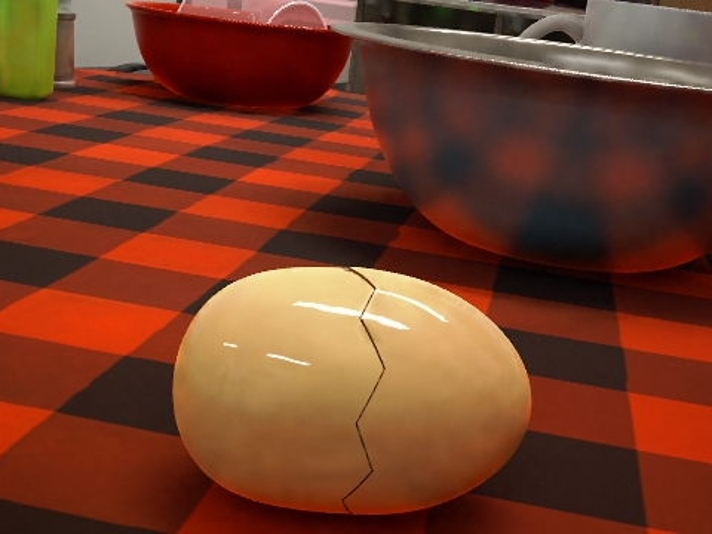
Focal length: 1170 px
(1) At what distance from the camera does the steel bowl located at (484,143) appear? Give it in millimeters.
Solution: About 392mm.
(2) Can you tell how far the green bottle located at (27,70) is from the camera? Give it in millimeters.
Solution: About 682mm.
(3) camera distance: point (456,248) less than the egg located at (470,384)?
Solution: No.
(4) Range to the red bowl located at (282,66)? Give it in millimeters.
Solution: About 751mm.
(5) What distance is there between the egg located at (470,384) and the green bottle located at (27,70)? Give it in millimeters.
Solution: About 546mm.
(6) distance from camera to point (12,285)? Give it in millimeters.
Solution: About 326mm.
(7) How far is it from point (662,263) over to the steel bowl located at (484,143)? Give it in millimeters.
Solution: About 85mm.
